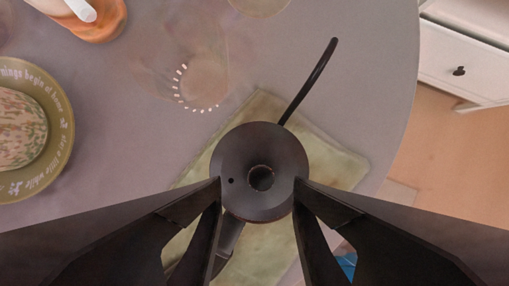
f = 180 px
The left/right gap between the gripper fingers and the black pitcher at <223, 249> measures 0.024 meters left.
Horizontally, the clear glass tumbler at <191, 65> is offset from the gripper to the left.
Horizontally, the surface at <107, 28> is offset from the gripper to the left.
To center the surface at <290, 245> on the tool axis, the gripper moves 0.043 meters right and 0.133 meters down.
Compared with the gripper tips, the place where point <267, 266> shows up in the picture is lower.
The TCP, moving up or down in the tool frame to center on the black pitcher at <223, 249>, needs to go 0.065 meters down.
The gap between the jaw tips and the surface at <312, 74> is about 0.096 meters.
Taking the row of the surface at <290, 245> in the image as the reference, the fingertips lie above it.
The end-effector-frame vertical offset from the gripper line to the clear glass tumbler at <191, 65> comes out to 0.076 meters up.
